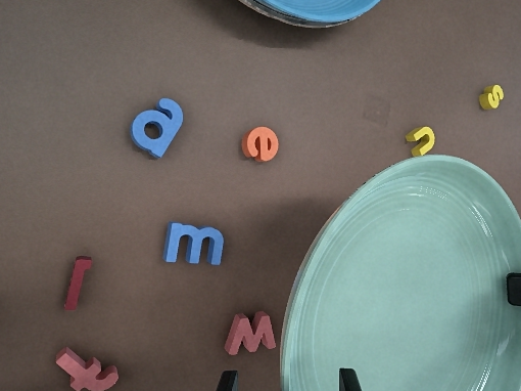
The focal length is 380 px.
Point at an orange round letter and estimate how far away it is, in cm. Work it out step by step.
Pixel: (265, 146)
Edge pixels: (242, 144), (277, 144)
Size in pixels = 277 - 242 = 35 px
True size ≈ 2.6 cm
Depth = focal length * true size / size in pixels = 380 * 2.6 / 35 = 28.2 cm
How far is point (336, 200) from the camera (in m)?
0.32
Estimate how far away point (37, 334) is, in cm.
21.7
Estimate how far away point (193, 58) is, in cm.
25.5
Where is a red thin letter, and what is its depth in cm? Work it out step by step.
Pixel: (72, 297)
Edge pixels: (71, 309), (84, 256)
Size in pixels = sqrt((84 - 71)^2 + (309 - 256)^2) = 55 px
True size ≈ 3.1 cm
Depth = focal length * true size / size in pixels = 380 * 3.1 / 55 = 21.4 cm
